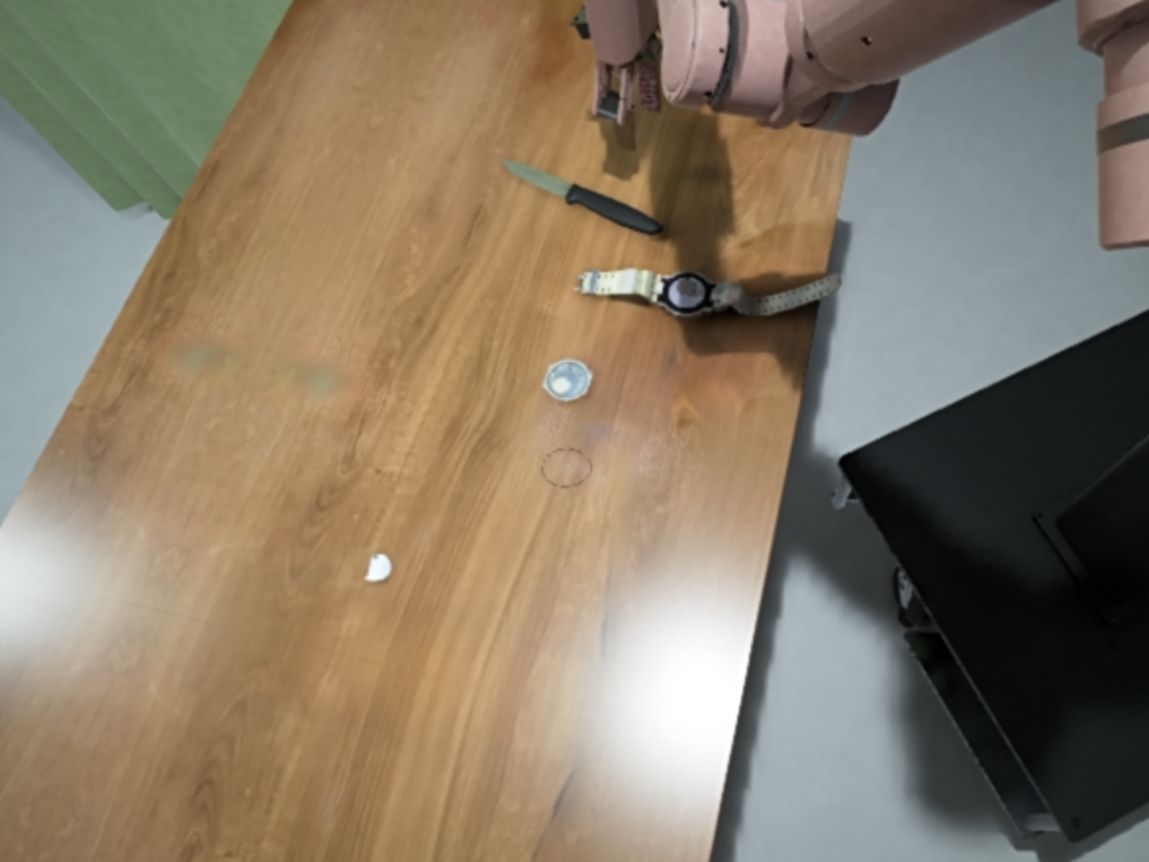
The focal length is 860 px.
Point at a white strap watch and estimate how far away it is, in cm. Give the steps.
Pixel: (679, 302)
Edge pixels: (580, 292), (823, 297)
Apparent span = √((823 - 580)² + (297 - 292)²) = 243 px
Physical span ≈ 24.0 cm
Distance from the camera = focal length × physical span / apparent span = 860 × 24.0 / 243 = 84.9 cm
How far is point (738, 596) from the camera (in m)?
0.749
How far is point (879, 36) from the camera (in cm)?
38.2
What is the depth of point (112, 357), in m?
0.869
